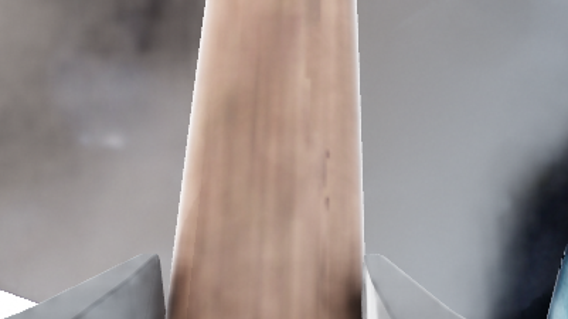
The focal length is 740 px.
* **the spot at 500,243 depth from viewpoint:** 331 millimetres
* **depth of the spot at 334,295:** 112 millimetres
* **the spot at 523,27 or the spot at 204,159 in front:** The spot at 204,159
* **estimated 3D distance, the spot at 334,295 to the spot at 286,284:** 8 millimetres
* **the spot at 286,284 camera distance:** 111 millimetres
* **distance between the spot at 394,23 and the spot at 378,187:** 68 millimetres
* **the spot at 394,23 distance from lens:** 295 millimetres
